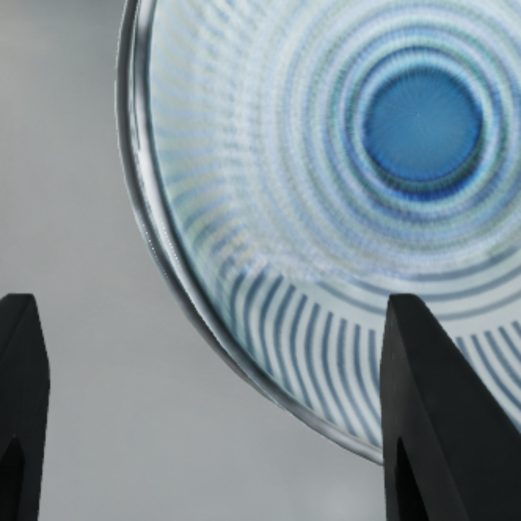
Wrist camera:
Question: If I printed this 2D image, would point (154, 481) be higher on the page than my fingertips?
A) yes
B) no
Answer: B

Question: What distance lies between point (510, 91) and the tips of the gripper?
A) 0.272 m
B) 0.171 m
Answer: B

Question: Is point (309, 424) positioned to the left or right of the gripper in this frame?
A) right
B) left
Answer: A

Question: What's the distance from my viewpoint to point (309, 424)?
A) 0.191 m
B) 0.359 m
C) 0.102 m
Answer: A

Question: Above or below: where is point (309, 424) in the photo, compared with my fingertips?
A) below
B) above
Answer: A

